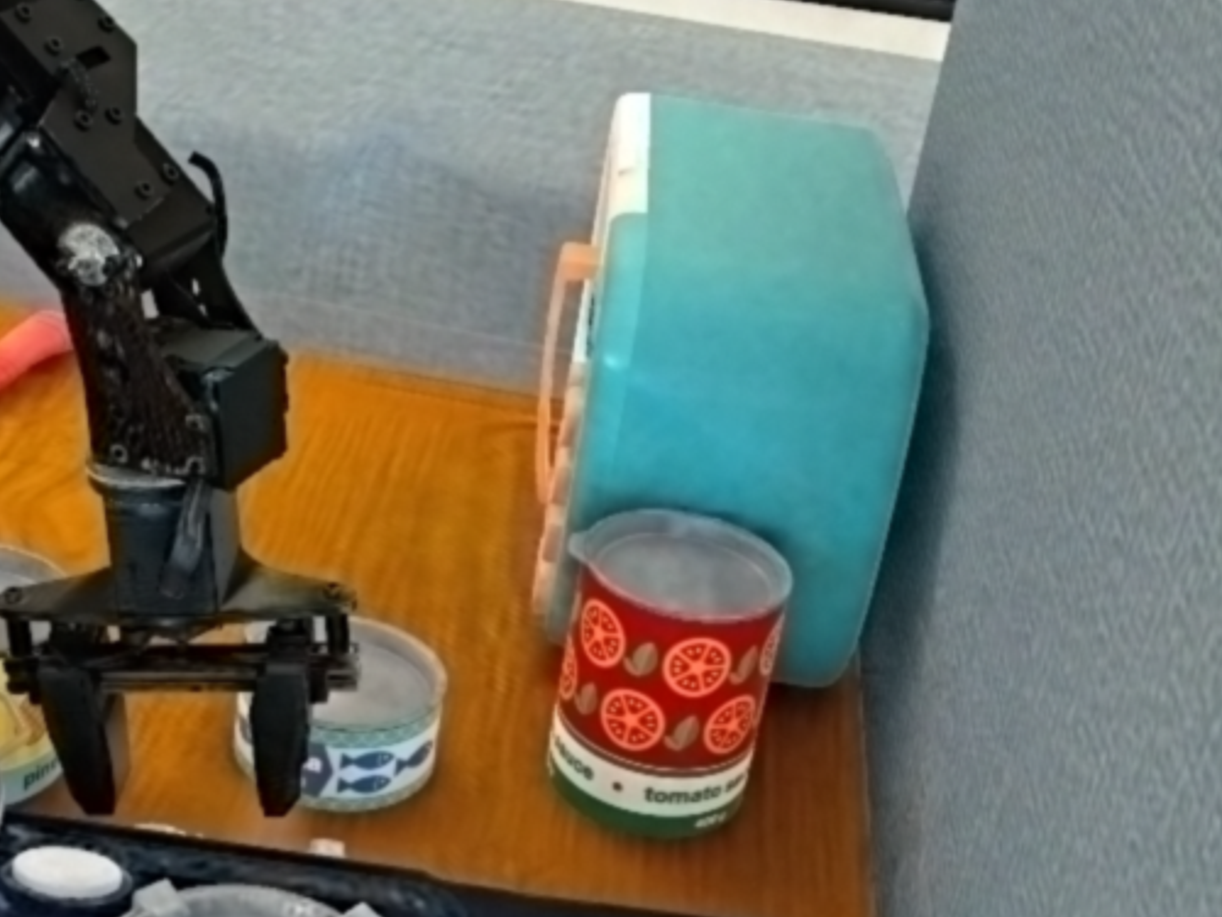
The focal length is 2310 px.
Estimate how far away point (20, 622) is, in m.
0.65
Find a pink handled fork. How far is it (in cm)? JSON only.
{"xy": [32, 348], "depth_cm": 93.7}
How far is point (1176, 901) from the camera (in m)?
0.44
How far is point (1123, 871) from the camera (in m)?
0.48
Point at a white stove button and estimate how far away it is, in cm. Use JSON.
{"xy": [40, 869], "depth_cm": 61.2}
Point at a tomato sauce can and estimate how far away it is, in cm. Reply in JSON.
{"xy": [687, 649], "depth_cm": 69.9}
